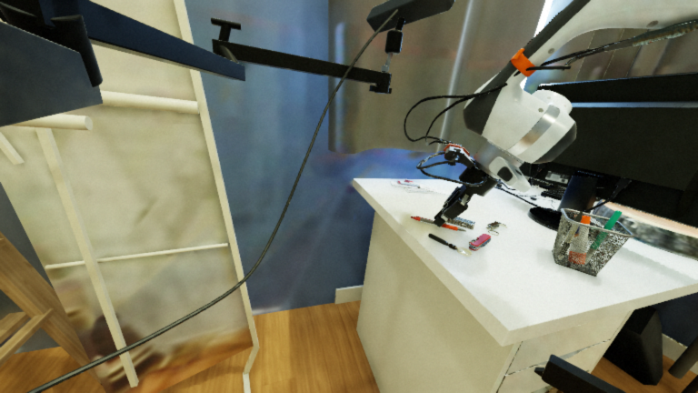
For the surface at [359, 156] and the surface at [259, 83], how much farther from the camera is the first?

About 8.2 in.

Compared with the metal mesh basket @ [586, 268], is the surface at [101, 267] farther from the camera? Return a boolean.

True

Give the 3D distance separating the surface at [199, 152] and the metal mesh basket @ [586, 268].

About 36.8 in.

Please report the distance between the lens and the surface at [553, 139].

About 15.2 in.

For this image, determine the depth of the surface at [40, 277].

About 25.3 in.

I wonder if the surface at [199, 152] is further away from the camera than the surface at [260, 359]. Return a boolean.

False

